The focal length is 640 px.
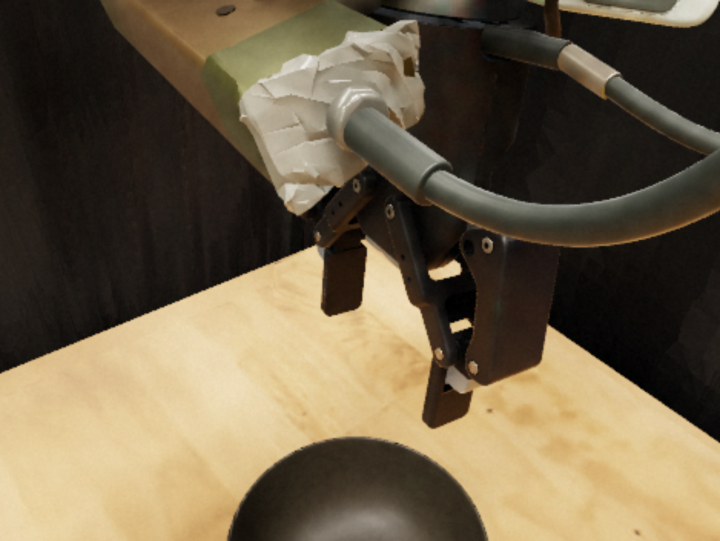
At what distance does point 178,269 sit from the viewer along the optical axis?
2.572 ft

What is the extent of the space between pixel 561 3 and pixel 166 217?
24.55 inches

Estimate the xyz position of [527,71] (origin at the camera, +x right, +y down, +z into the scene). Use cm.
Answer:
(5.8, -6.9, 22.1)

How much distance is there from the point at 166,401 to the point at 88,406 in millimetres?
63

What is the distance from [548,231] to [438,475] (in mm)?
407

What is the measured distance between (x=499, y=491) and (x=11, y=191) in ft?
1.686

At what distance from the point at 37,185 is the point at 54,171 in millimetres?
20

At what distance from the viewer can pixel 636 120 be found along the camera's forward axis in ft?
1.987

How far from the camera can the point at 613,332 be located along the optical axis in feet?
2.319

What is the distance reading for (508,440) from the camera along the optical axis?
0.574 m

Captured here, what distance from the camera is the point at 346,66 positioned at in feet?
0.424

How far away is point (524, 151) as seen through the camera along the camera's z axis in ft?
2.390

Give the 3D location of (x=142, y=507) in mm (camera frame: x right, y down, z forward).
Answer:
(-163, 178, 496)

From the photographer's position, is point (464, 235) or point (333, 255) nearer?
point (464, 235)

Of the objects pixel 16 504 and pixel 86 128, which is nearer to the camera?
pixel 16 504

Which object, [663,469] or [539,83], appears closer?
[663,469]

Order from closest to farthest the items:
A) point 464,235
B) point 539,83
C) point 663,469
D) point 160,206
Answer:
1. point 464,235
2. point 663,469
3. point 539,83
4. point 160,206

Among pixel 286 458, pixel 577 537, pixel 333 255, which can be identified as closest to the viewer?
pixel 333 255

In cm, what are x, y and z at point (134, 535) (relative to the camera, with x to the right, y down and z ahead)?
(-16.2, 19.1, 47.9)

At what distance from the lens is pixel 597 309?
28.12 inches

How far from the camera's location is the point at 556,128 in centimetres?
68.3

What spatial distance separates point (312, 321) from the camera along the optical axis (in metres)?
0.672

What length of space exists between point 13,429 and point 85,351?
0.308ft
